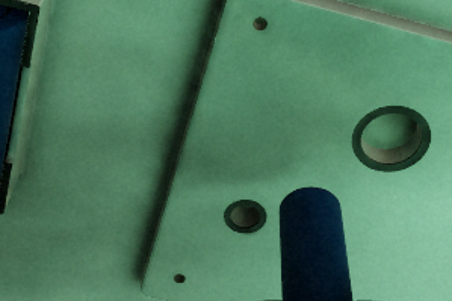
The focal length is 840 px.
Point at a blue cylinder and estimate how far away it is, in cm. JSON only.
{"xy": [307, 257], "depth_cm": 19.2}
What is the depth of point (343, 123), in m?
0.233
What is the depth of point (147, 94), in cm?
23.8
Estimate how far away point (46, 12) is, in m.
0.217
